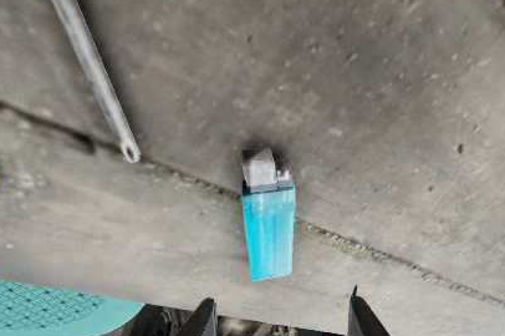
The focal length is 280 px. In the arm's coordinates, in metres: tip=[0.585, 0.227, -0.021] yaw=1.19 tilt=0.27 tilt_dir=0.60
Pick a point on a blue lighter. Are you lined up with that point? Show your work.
Blue lighter: pixel (269, 196)
Where the gripper would land: (265, 218)
Gap right in the image ~ 0.002 m
Gap up in the image ~ 0.014 m
Image right, in the arm's axes = (cos(yaw), sin(yaw)) = (cos(1.19), sin(1.19)) = (0.372, 0.928)
Image up, in the arm's axes = (-sin(yaw), cos(yaw)) = (-0.928, 0.372)
Move = gap right * image right + gap up * image up = 0.002 * (0.372, 0.928) + 0.014 * (-0.928, 0.372) = (-0.012, 0.007) m
New position = tip + move = (0.585, 0.227) + (-0.012, 0.007) = (0.573, 0.234) m
Length of the move = sqrt((-0.012)**2 + 0.007**2) = 0.014 m
Lined up (within 0.02 m)? 0.014 < 0.02, so yes
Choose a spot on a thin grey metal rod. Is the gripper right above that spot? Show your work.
Thin grey metal rod: pixel (81, 46)
Where the gripper would land: (265, 218)
Gap right in the image ~ -0.053 m
Gap up in the image ~ 0.076 m
Image right, in the arm's axes = (cos(yaw), sin(yaw)) = (cos(1.19), sin(1.19)) = (0.372, 0.928)
Image up, in the arm's axes = (-sin(yaw), cos(yaw)) = (-0.928, 0.372)
Move = gap right * image right + gap up * image up = -0.053 * (0.372, 0.928) + 0.076 * (-0.928, 0.372) = (-0.090, -0.021) m
New position = tip + move = (0.585, 0.227) + (-0.090, -0.021) = (0.495, 0.206) m
Length of the move = sqrt((-0.090)**2 + (-0.021)**2) = 0.092 m
Lined up (within 0.02 m)? 0.092 >= 0.02, so no
